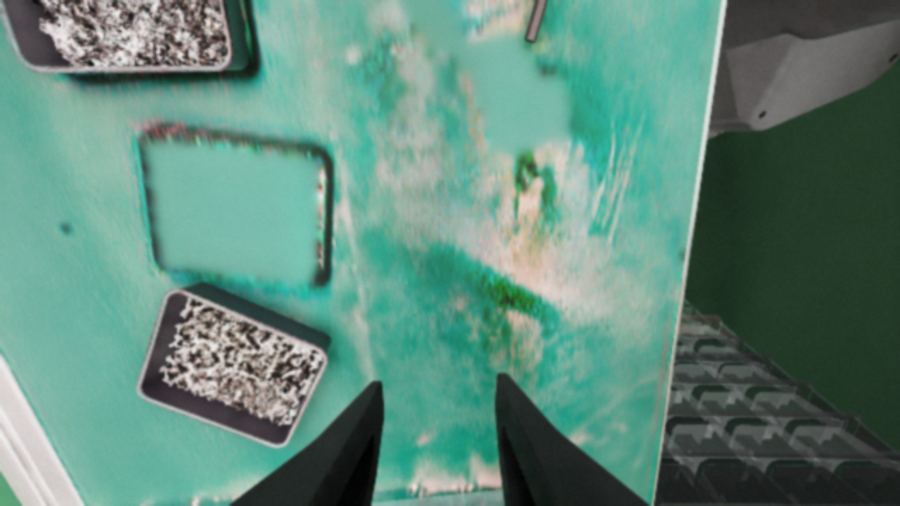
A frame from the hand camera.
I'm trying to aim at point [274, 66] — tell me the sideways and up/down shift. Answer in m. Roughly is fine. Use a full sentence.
The alignment correction needed for point [274, 66] in the gripper's own frame is 0.08 m to the left and 0.10 m up.

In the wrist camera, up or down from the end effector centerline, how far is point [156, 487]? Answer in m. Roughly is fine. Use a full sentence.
Aligning the fingers with point [156, 487], as seen in the wrist camera, takes a vertical move of 0.16 m down.

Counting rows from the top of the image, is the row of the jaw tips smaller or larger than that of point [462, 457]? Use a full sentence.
The row number is smaller for the jaw tips.

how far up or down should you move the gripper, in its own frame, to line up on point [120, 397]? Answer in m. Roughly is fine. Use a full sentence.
Relative to where the jaws point in the wrist view, point [120, 397] is 0.09 m down.

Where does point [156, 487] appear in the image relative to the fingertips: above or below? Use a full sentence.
Point [156, 487] appears below the fingertips in the image.

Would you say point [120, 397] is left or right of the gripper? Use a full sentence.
To line up with point [120, 397], the gripper must shift left.

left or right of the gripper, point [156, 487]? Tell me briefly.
Relative to the gripper, point [156, 487] is on the left.

